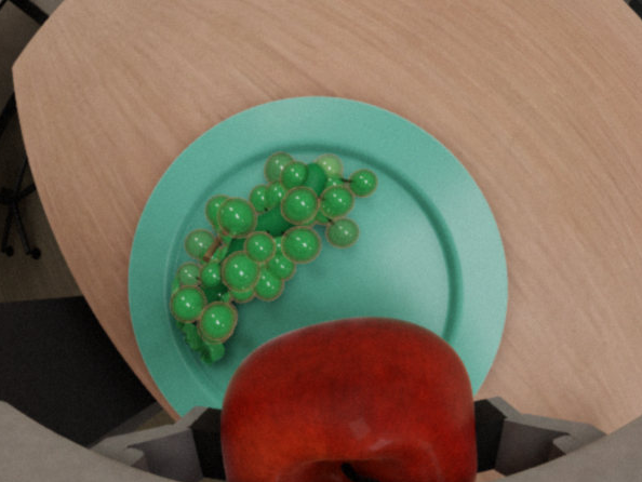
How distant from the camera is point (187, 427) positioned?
64mm

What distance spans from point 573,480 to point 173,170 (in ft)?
0.719

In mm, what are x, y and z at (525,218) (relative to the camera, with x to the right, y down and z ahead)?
(135, -16, 163)

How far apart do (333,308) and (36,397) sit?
0.237 m

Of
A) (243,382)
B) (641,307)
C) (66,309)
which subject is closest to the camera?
(243,382)

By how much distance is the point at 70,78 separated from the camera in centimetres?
22.0

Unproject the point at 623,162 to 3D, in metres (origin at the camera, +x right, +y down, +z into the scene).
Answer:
(0.262, -0.072, 0.155)

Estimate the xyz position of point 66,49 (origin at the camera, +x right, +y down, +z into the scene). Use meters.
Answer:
(-0.340, -0.256, 0.231)

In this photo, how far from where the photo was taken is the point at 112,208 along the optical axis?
0.637 feet

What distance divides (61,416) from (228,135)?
0.799ft

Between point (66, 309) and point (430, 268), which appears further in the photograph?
point (66, 309)

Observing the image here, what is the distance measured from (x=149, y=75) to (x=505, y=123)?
0.288 metres

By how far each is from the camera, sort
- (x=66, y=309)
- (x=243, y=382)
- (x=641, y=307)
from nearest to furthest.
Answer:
(x=243, y=382) → (x=641, y=307) → (x=66, y=309)

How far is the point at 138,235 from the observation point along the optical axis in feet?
0.572

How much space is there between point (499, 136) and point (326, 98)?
120 mm

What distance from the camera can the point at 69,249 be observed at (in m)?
0.197

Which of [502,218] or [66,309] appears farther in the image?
[66,309]

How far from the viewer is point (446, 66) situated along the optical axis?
177mm

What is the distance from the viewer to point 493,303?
14.9cm

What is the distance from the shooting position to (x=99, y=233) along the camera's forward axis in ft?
0.636

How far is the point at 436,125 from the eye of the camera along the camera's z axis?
6.86 inches

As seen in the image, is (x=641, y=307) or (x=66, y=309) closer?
(x=641, y=307)

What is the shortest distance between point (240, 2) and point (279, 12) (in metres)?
0.046
